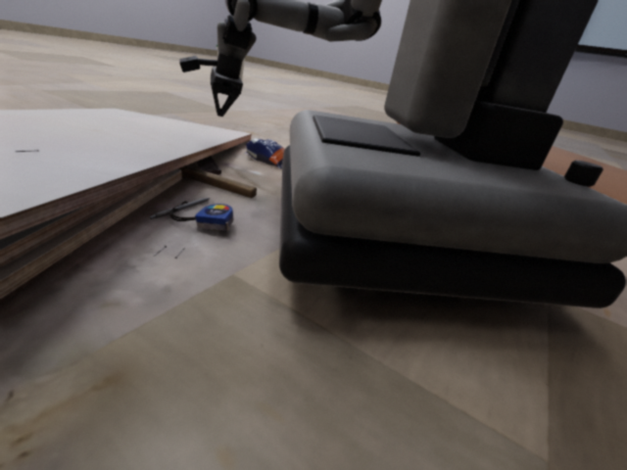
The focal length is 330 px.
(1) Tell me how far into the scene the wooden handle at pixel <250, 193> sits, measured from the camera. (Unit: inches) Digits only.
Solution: 29.5
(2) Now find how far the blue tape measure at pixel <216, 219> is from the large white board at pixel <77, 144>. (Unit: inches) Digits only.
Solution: 12.1
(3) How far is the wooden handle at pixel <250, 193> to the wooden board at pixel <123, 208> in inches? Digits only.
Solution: 10.5
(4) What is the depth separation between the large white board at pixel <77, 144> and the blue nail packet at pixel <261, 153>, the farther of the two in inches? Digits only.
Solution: 14.4
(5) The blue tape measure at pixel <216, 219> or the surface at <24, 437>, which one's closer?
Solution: surface at <24, 437>
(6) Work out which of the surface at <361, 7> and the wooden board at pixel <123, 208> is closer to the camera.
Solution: wooden board at pixel <123, 208>
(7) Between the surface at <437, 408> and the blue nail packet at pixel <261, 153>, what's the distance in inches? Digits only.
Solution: 32.1
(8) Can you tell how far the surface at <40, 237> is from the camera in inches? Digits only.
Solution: 16.5
